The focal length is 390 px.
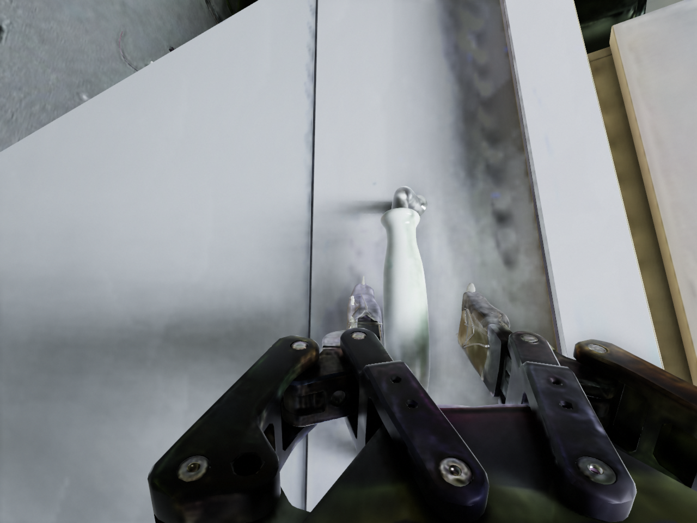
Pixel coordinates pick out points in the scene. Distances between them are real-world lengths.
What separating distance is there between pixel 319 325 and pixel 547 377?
0.466 ft

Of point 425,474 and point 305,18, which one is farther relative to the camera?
point 305,18

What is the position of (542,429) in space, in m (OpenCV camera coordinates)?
(0.042, 0.036, 0.083)

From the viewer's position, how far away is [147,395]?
0.914 feet

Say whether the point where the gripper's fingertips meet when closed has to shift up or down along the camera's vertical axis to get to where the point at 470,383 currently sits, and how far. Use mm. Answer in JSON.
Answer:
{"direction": "down", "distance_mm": 33}

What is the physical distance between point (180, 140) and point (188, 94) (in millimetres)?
49

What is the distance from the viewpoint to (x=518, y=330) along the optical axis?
17.2cm

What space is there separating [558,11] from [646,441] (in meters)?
0.183

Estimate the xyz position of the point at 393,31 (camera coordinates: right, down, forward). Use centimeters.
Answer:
(3.0, -15.2, 25.4)

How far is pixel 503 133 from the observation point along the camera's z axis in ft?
0.653

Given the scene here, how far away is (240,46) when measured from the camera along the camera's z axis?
0.338 m

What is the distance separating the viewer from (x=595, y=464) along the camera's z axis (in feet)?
0.231

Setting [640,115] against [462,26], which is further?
[640,115]

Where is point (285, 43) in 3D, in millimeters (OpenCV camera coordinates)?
(-50, -174, 308)

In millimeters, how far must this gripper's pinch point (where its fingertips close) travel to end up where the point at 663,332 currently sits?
224

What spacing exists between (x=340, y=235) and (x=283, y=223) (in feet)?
0.159

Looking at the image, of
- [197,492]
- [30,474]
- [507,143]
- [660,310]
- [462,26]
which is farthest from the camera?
[30,474]

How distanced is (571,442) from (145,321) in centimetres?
30.5

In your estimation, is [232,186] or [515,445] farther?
[232,186]

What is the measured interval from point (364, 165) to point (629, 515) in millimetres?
202

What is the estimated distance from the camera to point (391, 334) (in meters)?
0.162

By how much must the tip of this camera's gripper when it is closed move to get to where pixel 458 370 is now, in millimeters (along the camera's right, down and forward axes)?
(21, 28, 9)

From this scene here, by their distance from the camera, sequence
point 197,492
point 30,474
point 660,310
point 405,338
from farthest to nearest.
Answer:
point 30,474, point 660,310, point 405,338, point 197,492

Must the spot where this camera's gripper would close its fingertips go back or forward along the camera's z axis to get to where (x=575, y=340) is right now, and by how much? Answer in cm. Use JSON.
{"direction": "back", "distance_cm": 2.8}

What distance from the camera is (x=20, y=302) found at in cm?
41.2

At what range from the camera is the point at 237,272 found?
26.8 cm

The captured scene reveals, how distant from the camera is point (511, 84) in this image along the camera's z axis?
204mm
